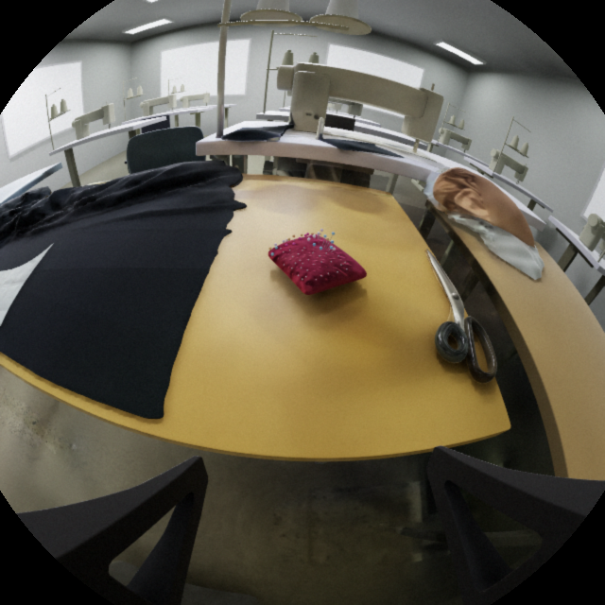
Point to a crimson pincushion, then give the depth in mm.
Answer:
[309, 267], 257 mm

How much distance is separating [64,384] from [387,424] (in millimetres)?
306

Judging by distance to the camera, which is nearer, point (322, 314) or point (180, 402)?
point (180, 402)

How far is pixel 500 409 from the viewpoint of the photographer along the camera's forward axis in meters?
0.19

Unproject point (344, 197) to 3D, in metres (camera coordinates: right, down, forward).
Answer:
(0.091, -0.229, 0.495)

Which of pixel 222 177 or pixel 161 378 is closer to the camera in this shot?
pixel 161 378

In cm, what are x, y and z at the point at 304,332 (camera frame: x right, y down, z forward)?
(0.2, 2.9, 23.9)

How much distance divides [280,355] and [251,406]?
0.05 metres

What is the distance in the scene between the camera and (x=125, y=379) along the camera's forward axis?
6.76 inches

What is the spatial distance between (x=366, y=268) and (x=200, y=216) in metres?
0.28

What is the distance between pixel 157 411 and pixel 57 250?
1.295 ft

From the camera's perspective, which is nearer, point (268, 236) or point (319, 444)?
point (319, 444)

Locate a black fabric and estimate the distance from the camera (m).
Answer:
[100,284], 0.242 m

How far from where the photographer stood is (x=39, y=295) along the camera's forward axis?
209 millimetres

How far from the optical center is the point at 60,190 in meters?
0.38

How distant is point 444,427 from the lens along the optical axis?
179mm

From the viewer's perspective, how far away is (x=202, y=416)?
0.17 meters

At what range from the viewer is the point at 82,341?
185 mm

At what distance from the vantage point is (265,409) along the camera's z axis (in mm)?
182
